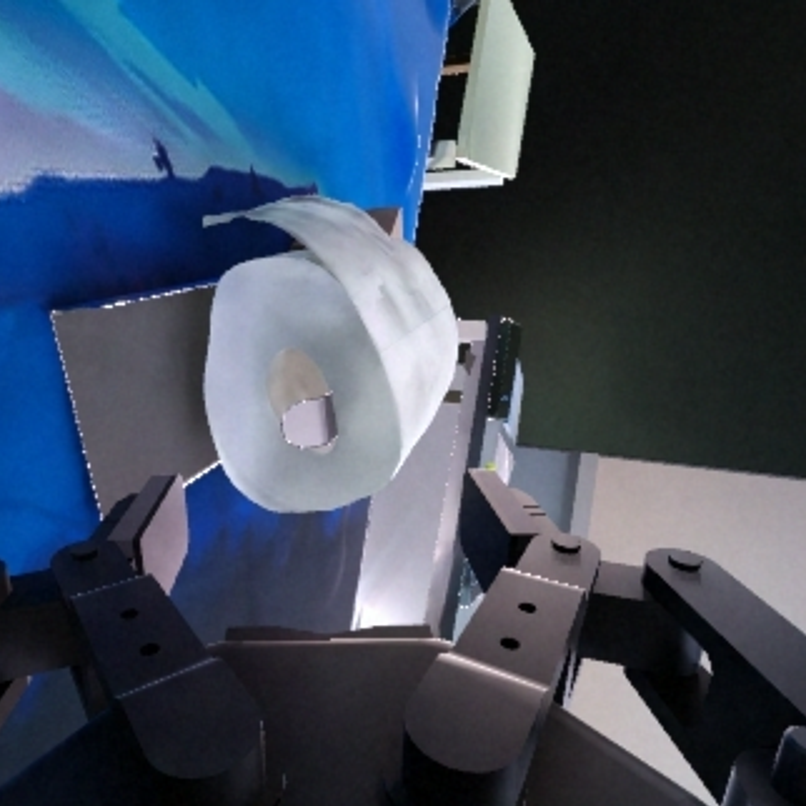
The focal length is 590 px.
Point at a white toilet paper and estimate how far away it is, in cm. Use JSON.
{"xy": [336, 291], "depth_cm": 22.4}
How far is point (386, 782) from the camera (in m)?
0.062
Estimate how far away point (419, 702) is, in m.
0.063
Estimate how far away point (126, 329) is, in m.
0.243
